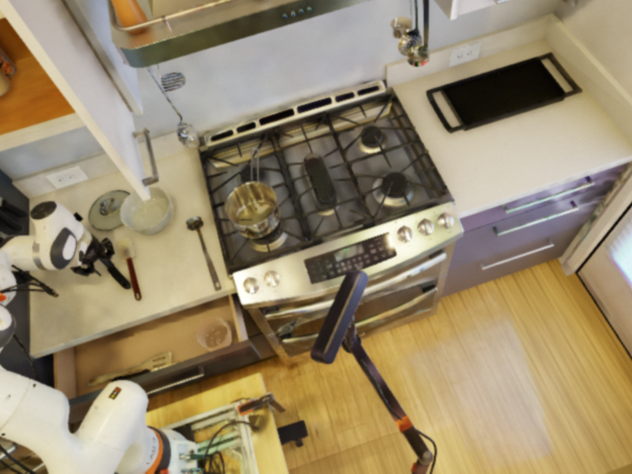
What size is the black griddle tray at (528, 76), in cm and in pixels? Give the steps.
Real span ≈ 52.7 cm
Edges: (435, 113), (568, 73)
Span in the image = √((568 - 435)² + (113 - 73)²) = 139 px
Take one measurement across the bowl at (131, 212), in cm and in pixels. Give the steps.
Real span ≈ 18.5 cm
Edges: (121, 220), (171, 203)
Span in the image = √((171 - 121)² + (220 - 203)²) = 53 px
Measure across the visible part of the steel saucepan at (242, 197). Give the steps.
Real span ≈ 16.8 cm
Edges: (223, 206), (271, 186)
Span in the image = √((271 - 223)² + (206 - 186)²) = 52 px
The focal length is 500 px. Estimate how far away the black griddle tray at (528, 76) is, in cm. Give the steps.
Distance from the camera = focal length · real span / span in the image = 500 · 52.7 / 139 = 189.6 cm
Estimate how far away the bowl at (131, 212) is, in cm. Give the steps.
Distance from the camera = focal length · real span / span in the image = 500 · 18.5 / 53 = 174.5 cm
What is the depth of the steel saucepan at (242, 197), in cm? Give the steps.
Distance from the camera = focal length · real span / span in the image = 500 · 16.8 / 52 = 161.5 cm
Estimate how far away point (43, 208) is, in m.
1.307
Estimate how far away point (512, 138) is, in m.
1.773
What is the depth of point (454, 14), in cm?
136.7
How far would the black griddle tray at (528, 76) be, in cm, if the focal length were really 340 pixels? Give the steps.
Distance from the camera = focal length · real span / span in the image = 340 · 52.7 / 139 = 128.9 cm
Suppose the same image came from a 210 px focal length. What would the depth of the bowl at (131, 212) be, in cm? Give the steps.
Distance from the camera = focal length · real span / span in the image = 210 · 18.5 / 53 = 73.3 cm
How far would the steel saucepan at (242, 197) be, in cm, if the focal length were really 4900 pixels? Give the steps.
Distance from the camera = focal length · real span / span in the image = 4900 · 16.8 / 52 = 1583.1 cm
